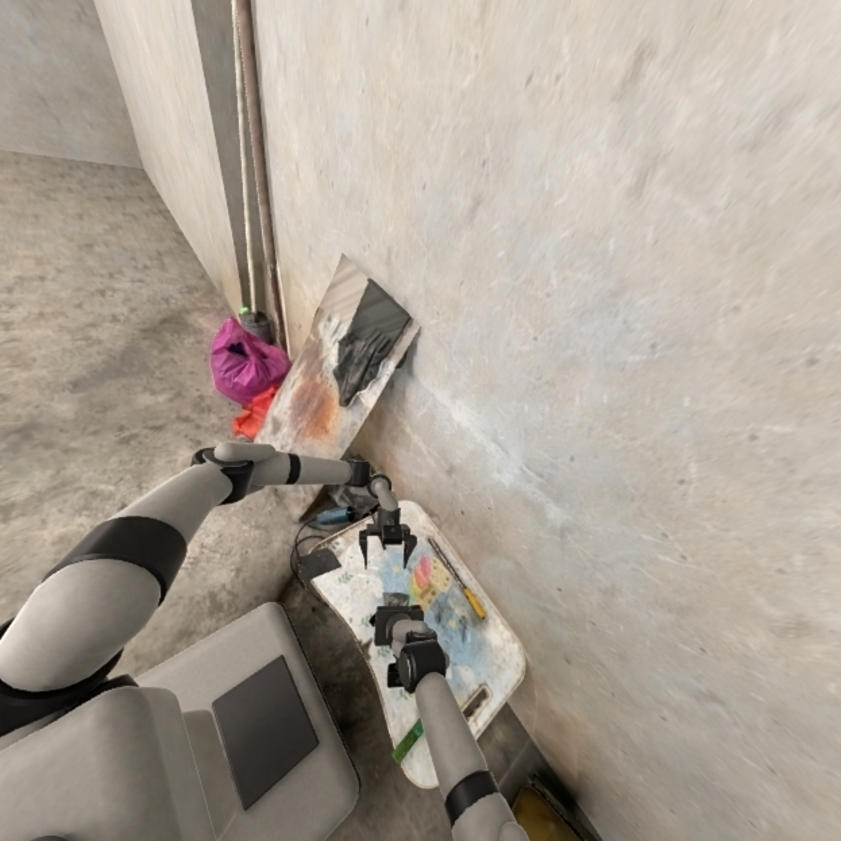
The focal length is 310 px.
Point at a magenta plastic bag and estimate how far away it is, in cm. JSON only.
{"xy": [235, 373], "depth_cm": 121.2}
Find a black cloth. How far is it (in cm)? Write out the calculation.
Pixel: (373, 339)
Endpoints: (338, 406), (390, 297)
Span in the image = sqrt((390 - 338)^2 + (406 - 297)^2) = 121 px
True span: about 33.9 cm
Distance = focal length * true span / span in the image = 310 * 33.9 / 121 = 86.9 cm
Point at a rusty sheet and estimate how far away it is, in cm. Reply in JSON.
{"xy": [315, 423], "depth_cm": 100.1}
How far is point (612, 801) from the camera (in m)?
0.79
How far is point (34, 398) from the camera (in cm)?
113.9
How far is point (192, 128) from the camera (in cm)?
123.4
